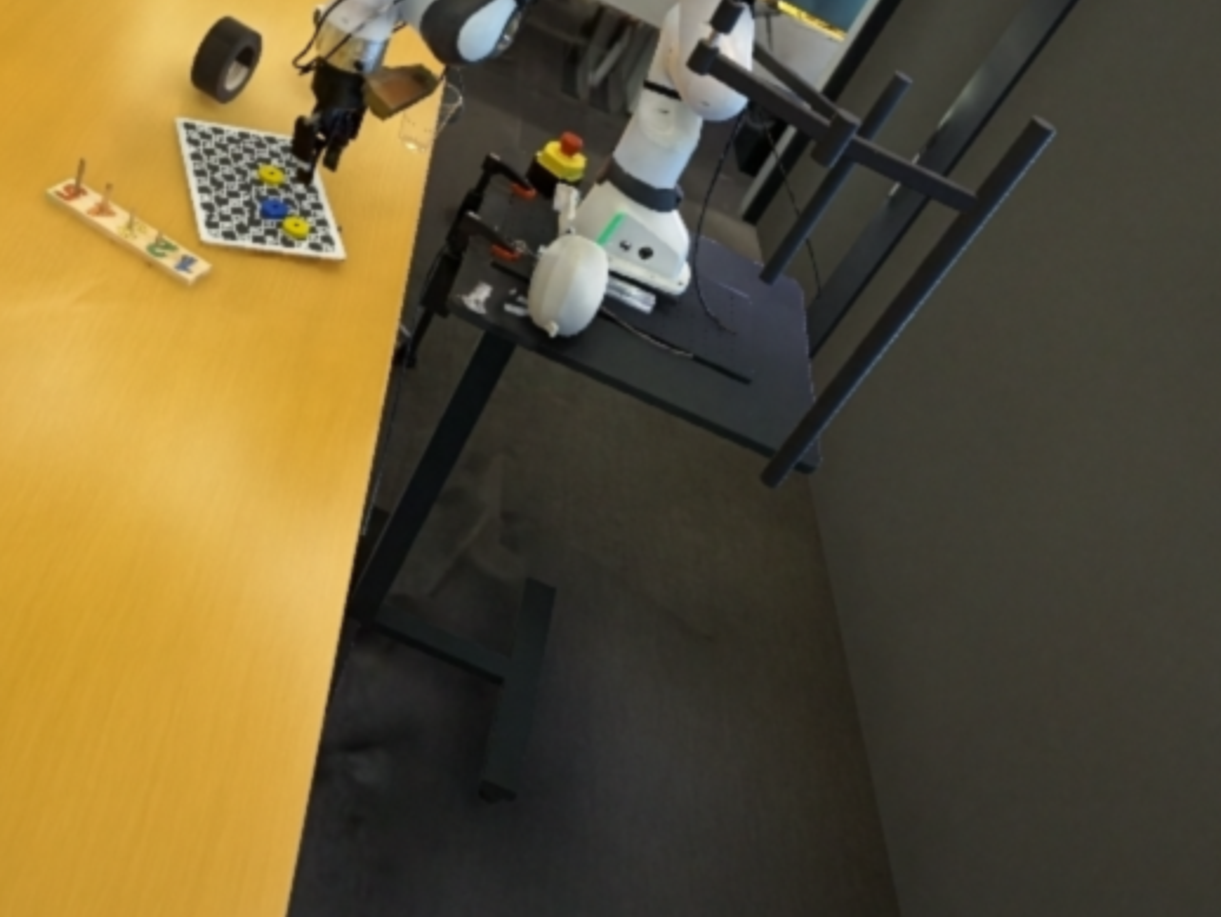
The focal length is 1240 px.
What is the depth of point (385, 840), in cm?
231.9
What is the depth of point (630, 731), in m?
2.79
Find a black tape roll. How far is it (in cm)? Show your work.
Location: (220, 76)
Opposite edges: (208, 96), (244, 23)
Span in the image = √((244 - 208)² + (96 - 23)²) = 81 px
Actual span ≈ 12.2 cm
Depth = focal length · actual span / span in the image = 1240 · 12.2 / 81 = 186.8 cm
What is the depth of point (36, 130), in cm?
167.1
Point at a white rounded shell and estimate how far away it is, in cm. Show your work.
Location: (564, 307)
Opposite edges: (542, 255), (607, 273)
Span in the image = √((607 - 542)² + (273 - 255)²) = 67 px
Actual span ≈ 9.7 cm
Depth = focal length · actual span / span in the image = 1240 · 9.7 / 67 = 179.5 cm
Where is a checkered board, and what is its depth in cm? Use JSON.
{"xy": [215, 156], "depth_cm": 179.7}
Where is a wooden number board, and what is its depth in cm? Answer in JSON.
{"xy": [142, 234], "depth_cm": 159.3}
